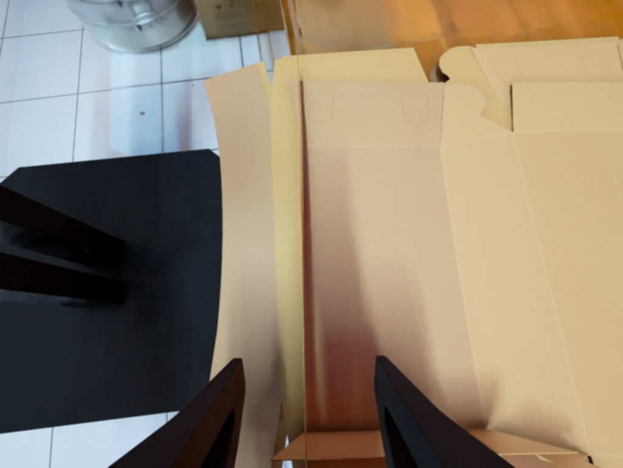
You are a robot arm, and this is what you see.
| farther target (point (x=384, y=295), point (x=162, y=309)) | point (x=162, y=309) |
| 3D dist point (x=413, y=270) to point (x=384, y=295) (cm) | 2.3 |
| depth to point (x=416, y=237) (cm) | 18.7 |
